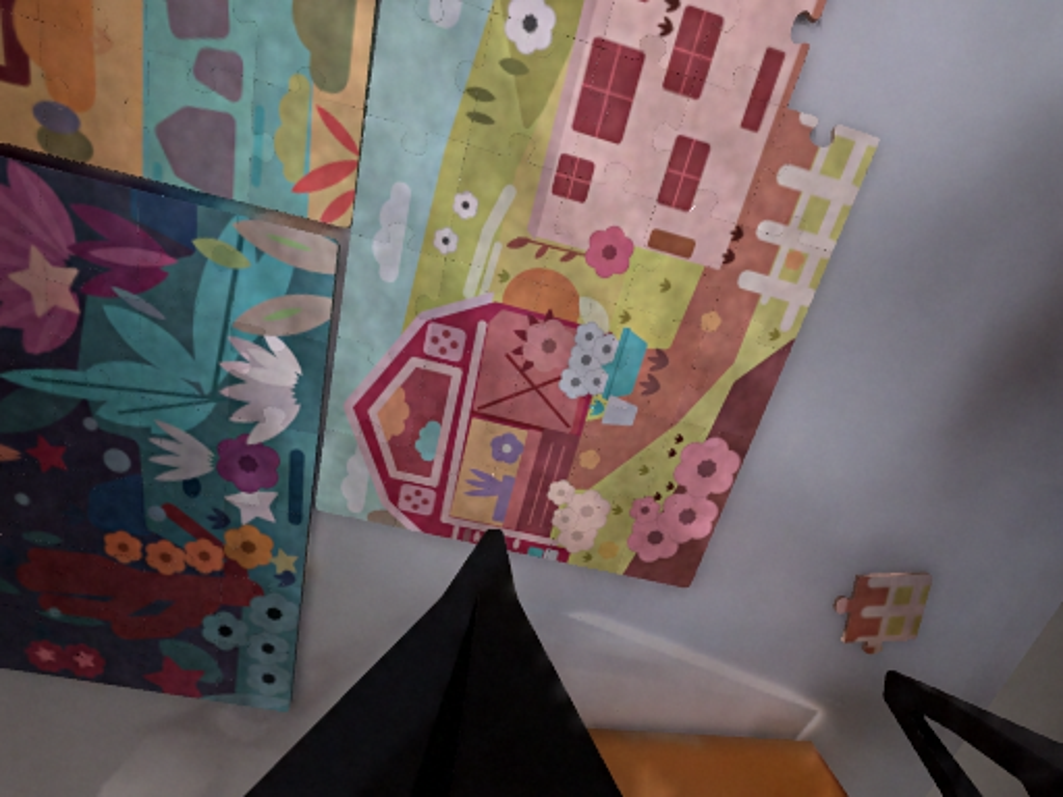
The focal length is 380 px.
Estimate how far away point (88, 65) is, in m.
0.165
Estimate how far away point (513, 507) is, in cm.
22.2
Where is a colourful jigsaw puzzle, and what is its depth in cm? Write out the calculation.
Pixel: (563, 426)
Edge pixels: (488, 419), (599, 446)
Apparent size = √((599 − 488)² + (446 − 419)²) = 114 px
Physical size ≈ 6.4 cm
Distance = focal length × physical size / apparent size = 380 × 6.4 / 114 = 21.3 cm
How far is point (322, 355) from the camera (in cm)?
19.8
